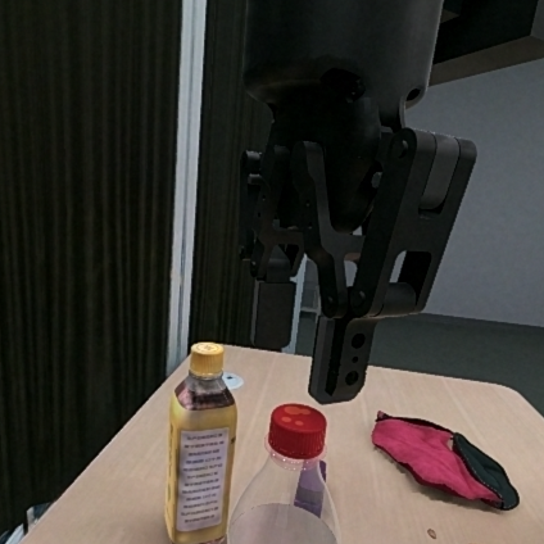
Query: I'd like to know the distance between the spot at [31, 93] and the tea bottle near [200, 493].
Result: 0.67m
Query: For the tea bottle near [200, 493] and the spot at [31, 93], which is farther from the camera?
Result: The spot at [31, 93]
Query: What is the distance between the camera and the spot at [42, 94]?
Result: 0.70m
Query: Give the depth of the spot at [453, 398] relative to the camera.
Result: 0.80m
